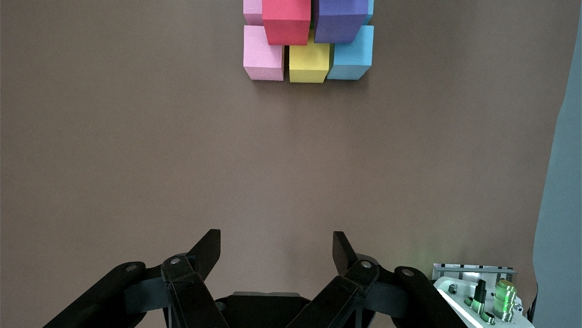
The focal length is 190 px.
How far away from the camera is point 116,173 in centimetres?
37.4

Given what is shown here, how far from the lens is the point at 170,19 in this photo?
0.344 meters

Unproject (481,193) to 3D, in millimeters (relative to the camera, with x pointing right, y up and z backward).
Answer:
(381, -60, -375)

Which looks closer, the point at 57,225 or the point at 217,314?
the point at 217,314

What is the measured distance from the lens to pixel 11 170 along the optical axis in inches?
14.76

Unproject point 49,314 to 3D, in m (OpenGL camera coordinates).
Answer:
(-0.525, -0.327, -0.407)

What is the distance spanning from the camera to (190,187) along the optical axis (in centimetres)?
37.6

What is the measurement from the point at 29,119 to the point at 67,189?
0.488ft

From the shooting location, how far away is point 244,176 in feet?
1.226

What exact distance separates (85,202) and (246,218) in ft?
1.076

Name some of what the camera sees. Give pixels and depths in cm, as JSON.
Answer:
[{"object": "pink block", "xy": [270, 61], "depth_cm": 29.4}, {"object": "yellow block", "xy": [301, 66], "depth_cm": 29.4}]

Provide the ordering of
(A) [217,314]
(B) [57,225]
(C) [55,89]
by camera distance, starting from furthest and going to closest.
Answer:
(B) [57,225]
(C) [55,89]
(A) [217,314]

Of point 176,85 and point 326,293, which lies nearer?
point 326,293

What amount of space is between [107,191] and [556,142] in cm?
206.5

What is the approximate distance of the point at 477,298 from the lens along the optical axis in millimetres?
322

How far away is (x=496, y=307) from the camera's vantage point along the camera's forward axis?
32.5 cm

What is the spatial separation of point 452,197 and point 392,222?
12.8cm

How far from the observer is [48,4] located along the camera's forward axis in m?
0.343
